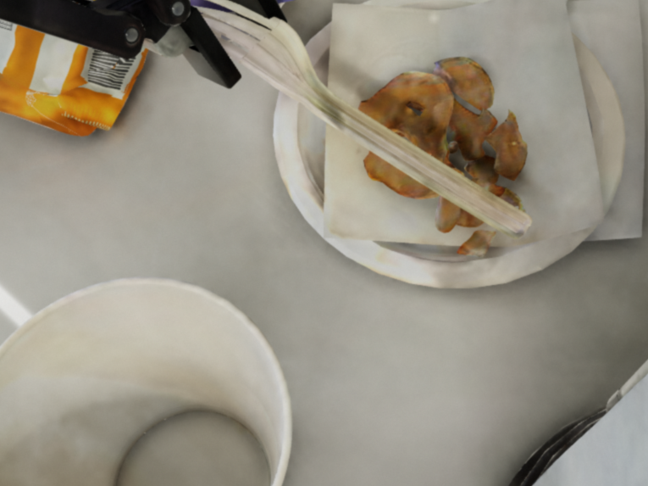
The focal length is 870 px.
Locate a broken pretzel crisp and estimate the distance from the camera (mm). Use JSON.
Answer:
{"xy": [462, 127], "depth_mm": 379}

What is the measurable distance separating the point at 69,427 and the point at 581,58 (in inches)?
10.44

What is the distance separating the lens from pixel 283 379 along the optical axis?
0.233 meters

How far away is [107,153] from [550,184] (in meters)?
0.196

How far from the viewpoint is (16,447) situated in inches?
10.13

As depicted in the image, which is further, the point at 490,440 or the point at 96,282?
the point at 96,282

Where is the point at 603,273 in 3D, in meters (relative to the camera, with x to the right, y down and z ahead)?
(0.116, 0.013, 0.363)

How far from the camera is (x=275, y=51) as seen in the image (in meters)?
0.314

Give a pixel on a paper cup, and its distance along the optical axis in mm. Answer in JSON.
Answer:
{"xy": [205, 405], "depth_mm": 333}

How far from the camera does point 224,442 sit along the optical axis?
1.090ft

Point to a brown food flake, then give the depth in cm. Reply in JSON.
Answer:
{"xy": [512, 164], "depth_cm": 37.0}

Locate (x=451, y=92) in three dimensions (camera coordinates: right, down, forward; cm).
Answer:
(5.6, -6.6, 38.0)

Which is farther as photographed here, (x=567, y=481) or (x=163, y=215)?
(x=163, y=215)

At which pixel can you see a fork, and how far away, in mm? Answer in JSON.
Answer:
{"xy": [291, 69], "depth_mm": 316}

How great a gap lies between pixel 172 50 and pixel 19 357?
0.115m

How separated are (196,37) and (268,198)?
10.1cm

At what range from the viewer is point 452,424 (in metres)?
0.340

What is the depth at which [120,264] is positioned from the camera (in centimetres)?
37.3

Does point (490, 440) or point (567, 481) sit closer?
point (567, 481)

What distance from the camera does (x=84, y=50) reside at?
0.386 meters

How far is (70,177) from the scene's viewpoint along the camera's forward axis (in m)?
0.391
